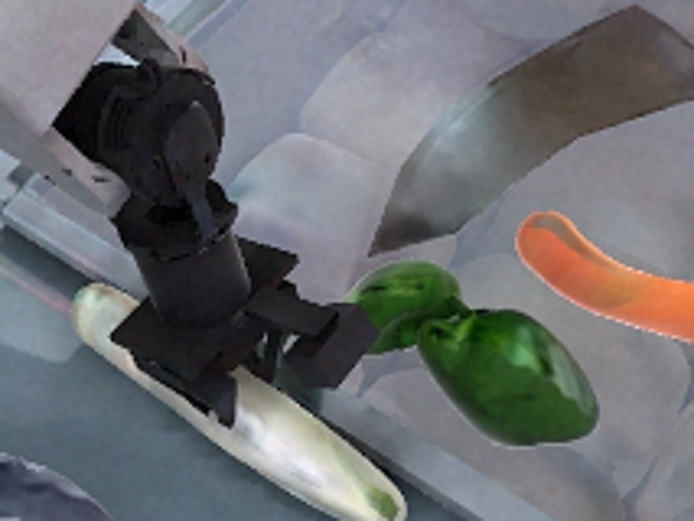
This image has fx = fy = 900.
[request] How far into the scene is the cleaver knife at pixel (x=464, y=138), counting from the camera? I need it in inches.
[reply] 31.0 inches
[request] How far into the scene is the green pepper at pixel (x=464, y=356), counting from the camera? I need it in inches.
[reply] 22.6 inches
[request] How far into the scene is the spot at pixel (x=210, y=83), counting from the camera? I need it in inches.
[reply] 17.0 inches
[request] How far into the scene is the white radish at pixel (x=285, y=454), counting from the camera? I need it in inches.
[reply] 22.0 inches
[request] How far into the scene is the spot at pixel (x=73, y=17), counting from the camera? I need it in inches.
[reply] 15.2 inches
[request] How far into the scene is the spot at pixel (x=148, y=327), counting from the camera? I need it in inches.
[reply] 20.1 inches
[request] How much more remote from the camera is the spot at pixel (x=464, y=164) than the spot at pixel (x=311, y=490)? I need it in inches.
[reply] 8.7 inches
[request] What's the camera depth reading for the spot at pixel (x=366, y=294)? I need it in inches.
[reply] 23.6 inches
